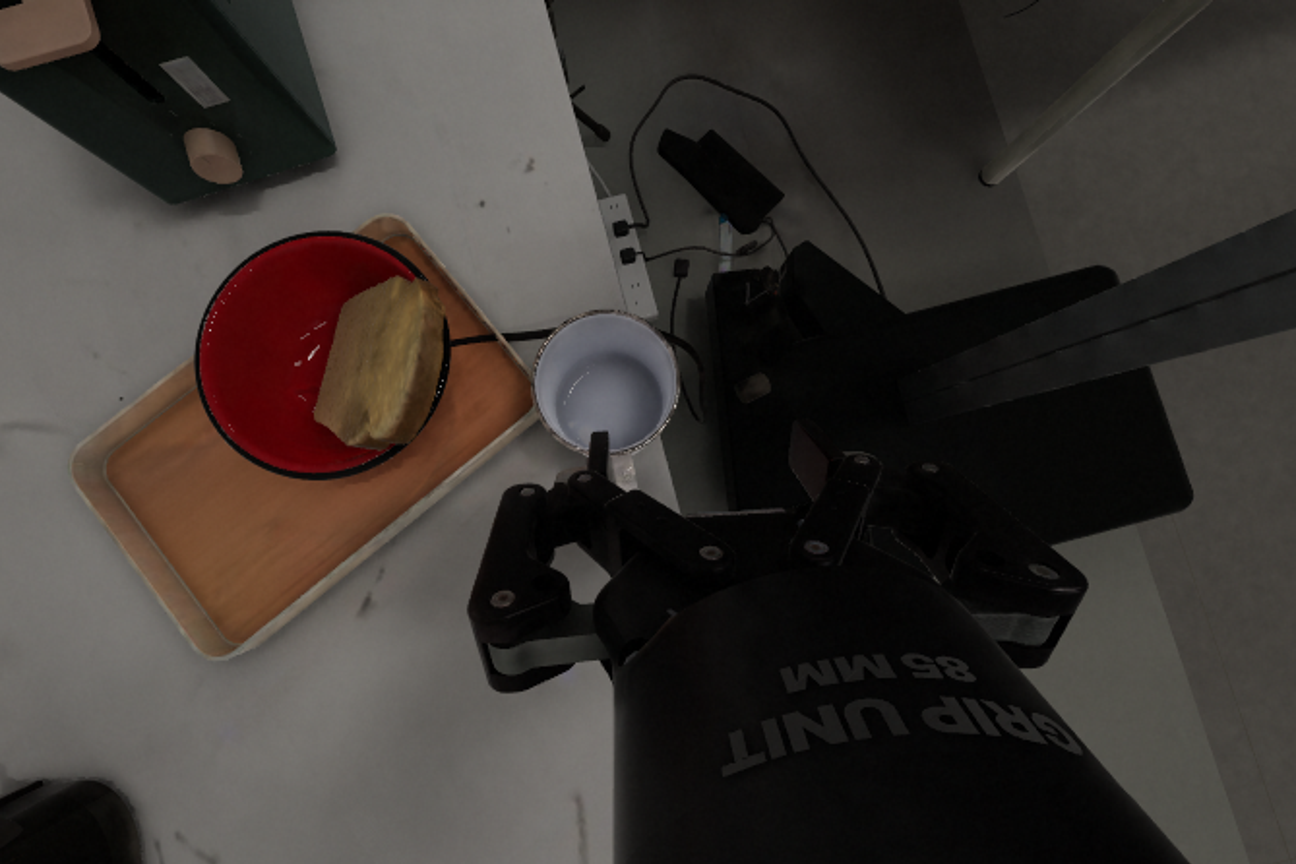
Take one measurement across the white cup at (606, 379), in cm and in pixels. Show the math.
Actual size ≈ 8.9 cm
Edge pixels: (572, 449), (639, 315)
Size in the image = √((639 − 572)² + (449 − 315)²) = 150 px
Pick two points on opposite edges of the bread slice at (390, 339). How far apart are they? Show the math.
Actual size ≈ 9.9 cm
Edge pixels: (363, 447), (406, 281)
Size in the image = √((406 − 363)² + (447 − 281)²) = 171 px
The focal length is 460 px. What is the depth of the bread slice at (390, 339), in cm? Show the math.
Distance = focal length × actual size / size in the image = 460 × 9.9 / 171 = 26.6 cm
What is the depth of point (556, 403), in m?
0.341
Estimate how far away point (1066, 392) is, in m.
0.761
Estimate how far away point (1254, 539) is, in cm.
86.0
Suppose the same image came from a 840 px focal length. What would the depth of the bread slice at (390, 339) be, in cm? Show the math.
Distance = focal length × actual size / size in the image = 840 × 9.9 / 171 = 48.6 cm
